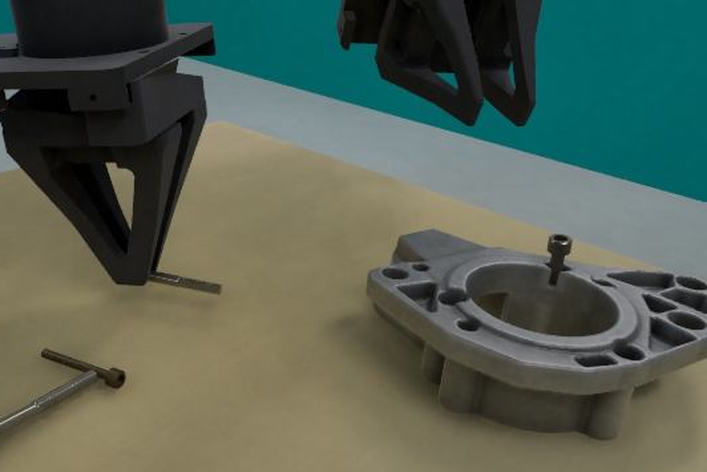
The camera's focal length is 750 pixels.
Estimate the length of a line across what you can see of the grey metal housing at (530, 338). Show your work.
Real span ≈ 12.3 cm
Edge pixels: (376, 312), (689, 365)
Span in pixels = √((689 - 376)² + (365 - 312)²) = 317 px
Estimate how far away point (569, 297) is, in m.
0.307
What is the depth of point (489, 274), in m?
0.309
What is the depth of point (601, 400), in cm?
26.3
